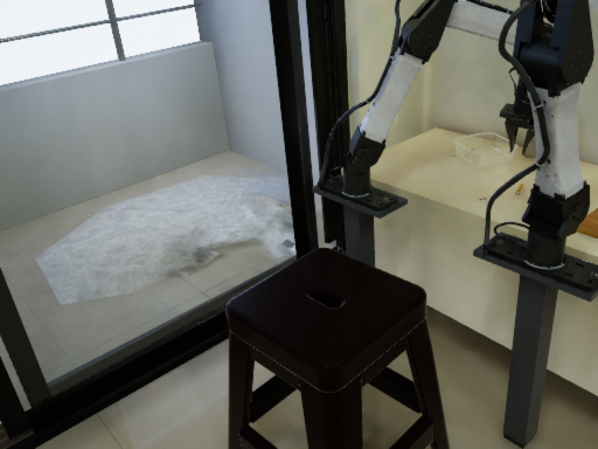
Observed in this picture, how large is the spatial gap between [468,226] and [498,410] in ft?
1.431

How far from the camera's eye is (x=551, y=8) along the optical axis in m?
0.799

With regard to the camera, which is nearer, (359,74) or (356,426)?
(356,426)

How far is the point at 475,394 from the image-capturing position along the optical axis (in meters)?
1.355

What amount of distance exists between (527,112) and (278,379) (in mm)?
790

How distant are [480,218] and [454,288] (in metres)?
0.220

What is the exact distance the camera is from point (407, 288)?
1016mm

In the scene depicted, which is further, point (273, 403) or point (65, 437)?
point (65, 437)

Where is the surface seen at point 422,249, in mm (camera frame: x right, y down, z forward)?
(304, 62, 1399)

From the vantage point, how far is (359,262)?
1106 mm

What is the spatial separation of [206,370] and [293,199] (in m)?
0.536

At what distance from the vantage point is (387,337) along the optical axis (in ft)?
3.074

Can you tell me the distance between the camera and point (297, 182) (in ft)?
5.388

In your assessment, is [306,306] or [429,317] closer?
[306,306]

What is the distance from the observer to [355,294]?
1.015 m

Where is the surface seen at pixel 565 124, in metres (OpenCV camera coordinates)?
(0.406, -0.152, 0.862)

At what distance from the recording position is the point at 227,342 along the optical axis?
63.46 inches
